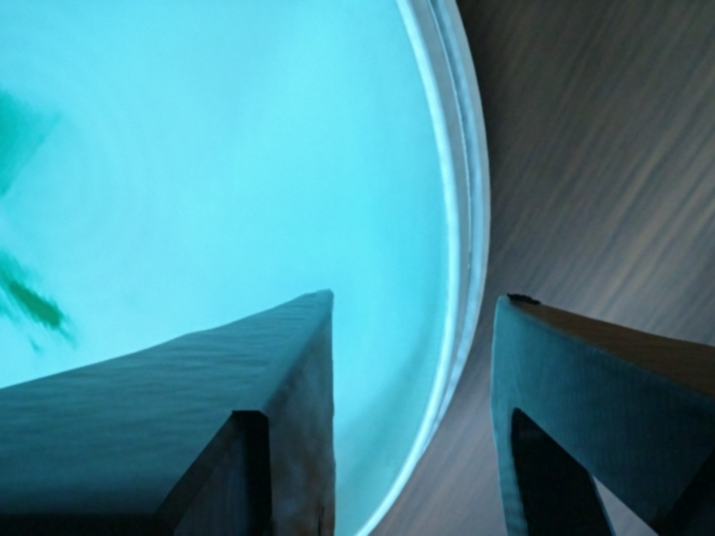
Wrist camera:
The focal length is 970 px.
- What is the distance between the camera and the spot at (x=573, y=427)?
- around 7.6 cm
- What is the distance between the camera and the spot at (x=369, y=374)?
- around 16.8 cm
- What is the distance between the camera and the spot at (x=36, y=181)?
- around 18.8 cm
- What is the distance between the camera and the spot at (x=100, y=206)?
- around 18.3 cm
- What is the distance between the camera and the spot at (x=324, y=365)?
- around 8.3 cm
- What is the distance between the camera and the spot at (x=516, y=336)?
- around 9.6 cm
